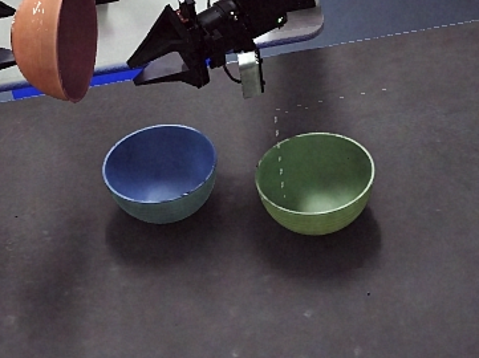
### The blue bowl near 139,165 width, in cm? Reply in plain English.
Best guess: 15cm.

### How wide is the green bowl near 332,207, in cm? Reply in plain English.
It measures about 15cm.

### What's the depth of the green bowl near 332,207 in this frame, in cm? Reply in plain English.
It's about 148cm away.

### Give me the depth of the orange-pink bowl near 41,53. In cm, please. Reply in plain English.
The depth is 131cm.

